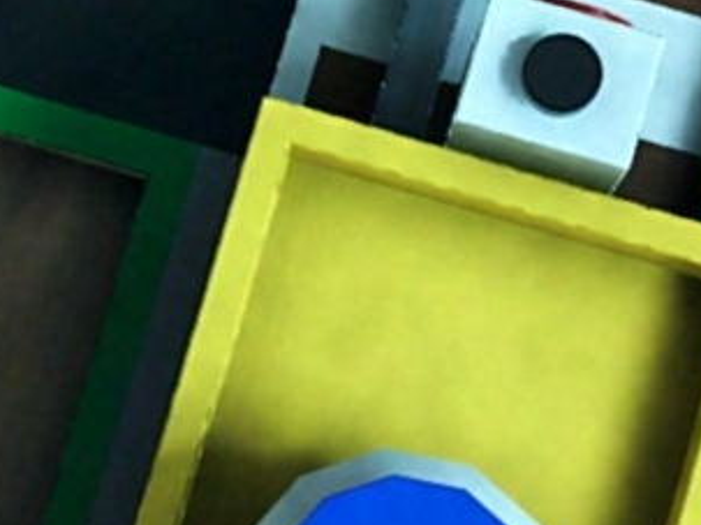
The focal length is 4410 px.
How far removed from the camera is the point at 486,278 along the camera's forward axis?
458 millimetres

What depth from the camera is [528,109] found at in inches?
17.30

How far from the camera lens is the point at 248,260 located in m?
0.445

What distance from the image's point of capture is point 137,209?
49.5cm

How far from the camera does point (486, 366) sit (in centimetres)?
45.7

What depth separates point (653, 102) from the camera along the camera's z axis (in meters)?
0.495

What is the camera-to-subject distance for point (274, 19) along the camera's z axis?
1.632 feet

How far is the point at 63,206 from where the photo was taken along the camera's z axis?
500 mm

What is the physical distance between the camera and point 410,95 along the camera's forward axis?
48.6cm
